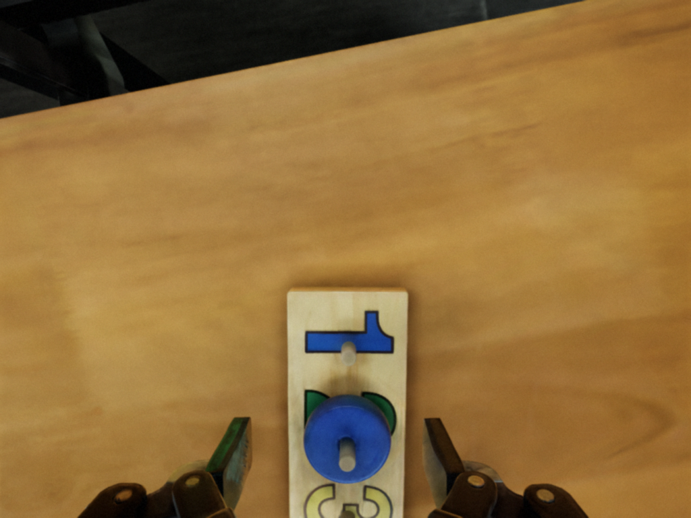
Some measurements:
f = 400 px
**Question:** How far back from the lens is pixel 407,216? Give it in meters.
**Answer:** 0.182

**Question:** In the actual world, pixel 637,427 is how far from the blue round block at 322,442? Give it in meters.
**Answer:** 0.152

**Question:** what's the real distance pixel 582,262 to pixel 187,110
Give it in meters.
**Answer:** 0.192

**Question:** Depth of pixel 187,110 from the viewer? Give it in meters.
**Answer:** 0.177

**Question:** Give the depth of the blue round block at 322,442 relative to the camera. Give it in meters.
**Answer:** 0.171

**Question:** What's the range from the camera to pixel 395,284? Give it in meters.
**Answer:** 0.186

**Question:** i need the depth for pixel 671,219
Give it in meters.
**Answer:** 0.182

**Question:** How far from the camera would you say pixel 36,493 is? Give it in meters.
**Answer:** 0.199

